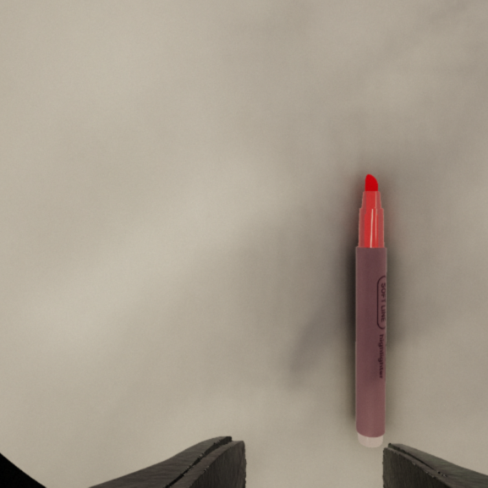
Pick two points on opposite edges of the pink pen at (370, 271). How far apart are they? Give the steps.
True size ≈ 10.2 cm
Endpoints: (370, 447), (371, 175)
Apparent size = sqrt((371 - 370)^2 + (447 - 175)^2) = 272 px
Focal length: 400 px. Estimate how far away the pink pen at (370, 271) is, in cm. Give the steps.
Depth = focal length * true size / apparent size = 400 * 10.2 / 272 = 15.0 cm
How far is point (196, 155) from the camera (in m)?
0.158
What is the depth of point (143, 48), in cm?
15.8
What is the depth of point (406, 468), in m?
0.088
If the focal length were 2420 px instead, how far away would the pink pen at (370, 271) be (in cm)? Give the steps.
Depth = focal length * true size / apparent size = 2420 * 10.2 / 272 = 90.8 cm
